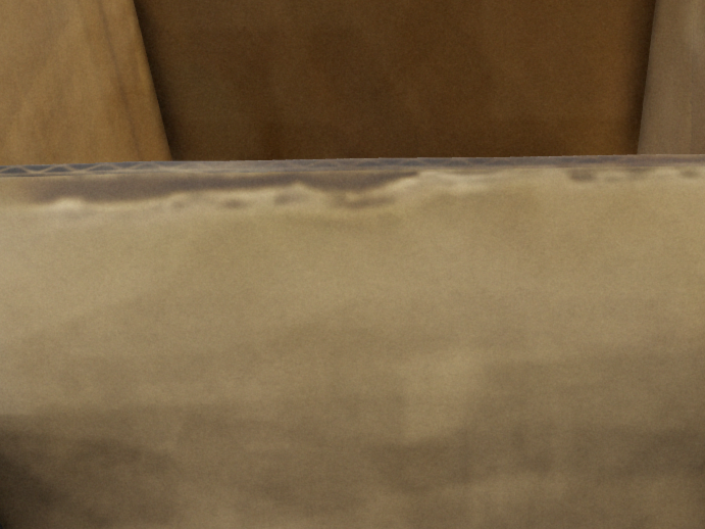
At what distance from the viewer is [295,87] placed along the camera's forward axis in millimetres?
164

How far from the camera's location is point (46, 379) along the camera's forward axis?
0.311ft

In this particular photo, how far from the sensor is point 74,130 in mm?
133

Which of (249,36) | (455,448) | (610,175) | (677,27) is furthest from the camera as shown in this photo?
(249,36)

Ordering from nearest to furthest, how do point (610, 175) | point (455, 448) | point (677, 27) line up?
point (610, 175) < point (455, 448) < point (677, 27)

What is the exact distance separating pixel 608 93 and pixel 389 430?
0.085 meters

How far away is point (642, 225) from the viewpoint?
77 millimetres

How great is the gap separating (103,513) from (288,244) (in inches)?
1.72

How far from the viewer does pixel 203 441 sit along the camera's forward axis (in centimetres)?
9.9

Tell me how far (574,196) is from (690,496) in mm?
40

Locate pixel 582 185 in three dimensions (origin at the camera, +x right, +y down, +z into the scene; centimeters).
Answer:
(1.7, -0.6, 7.5)

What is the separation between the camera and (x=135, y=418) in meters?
0.097

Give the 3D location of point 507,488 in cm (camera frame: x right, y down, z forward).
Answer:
(1.5, 2.2, 10.0)

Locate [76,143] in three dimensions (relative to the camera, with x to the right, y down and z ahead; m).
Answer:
(-0.035, -0.016, 0.133)

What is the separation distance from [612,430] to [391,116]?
0.279 ft

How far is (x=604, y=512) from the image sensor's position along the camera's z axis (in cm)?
10.2

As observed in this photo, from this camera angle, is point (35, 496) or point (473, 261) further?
point (35, 496)

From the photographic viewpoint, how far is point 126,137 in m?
0.153

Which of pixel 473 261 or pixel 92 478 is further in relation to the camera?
pixel 92 478

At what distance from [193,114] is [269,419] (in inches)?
3.38

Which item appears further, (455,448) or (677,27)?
(677,27)

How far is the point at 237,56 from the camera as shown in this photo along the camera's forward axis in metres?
0.162

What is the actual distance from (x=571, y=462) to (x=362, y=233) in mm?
34
